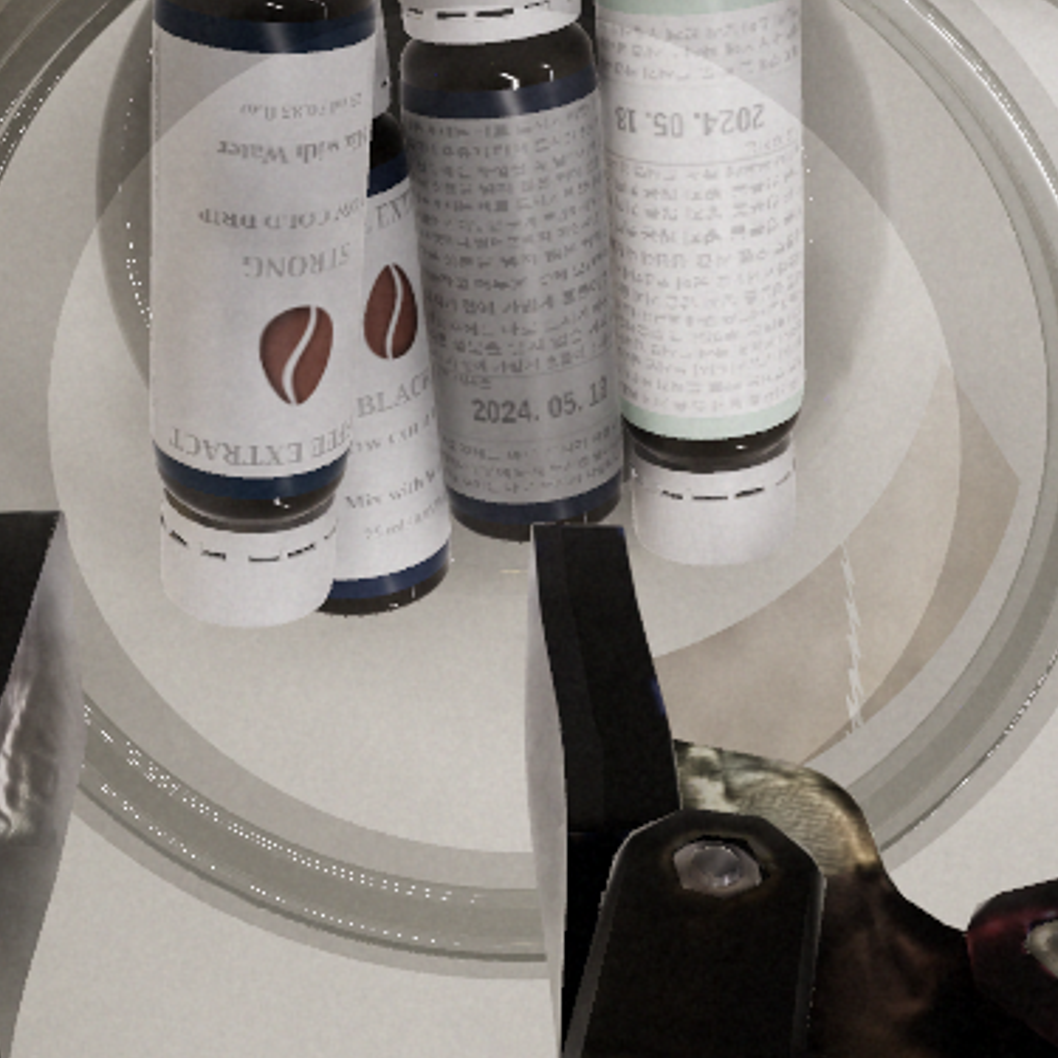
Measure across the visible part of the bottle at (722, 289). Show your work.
Physical size ≈ 2.3 cm
Edges: (612, 295), (803, 285)
Size in pixels = sqrt((803 - 612)^2 + (295 - 285)^2) = 191 px
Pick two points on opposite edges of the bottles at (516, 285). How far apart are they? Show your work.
Physical size ≈ 2.3 cm
Edges: (423, 295), (612, 275)
Size in pixels = sqrt((612 - 423)^2 + (295 - 275)^2) = 190 px
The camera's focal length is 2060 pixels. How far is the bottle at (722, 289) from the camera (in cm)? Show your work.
Distance = focal length * physical size / size in pixels = 2060 * 2.3 / 191 = 24.8 cm
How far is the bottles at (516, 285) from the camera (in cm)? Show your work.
Distance = focal length * physical size / size in pixels = 2060 * 2.3 / 190 = 24.9 cm
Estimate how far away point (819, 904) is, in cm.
11.1
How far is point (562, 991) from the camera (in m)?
0.127
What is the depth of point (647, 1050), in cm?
10.1
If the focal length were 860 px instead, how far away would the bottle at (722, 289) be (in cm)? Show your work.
Distance = focal length * physical size / size in pixels = 860 * 2.3 / 191 = 10.4 cm
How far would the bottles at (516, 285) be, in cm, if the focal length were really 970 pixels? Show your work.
Distance = focal length * physical size / size in pixels = 970 * 2.3 / 190 = 11.7 cm
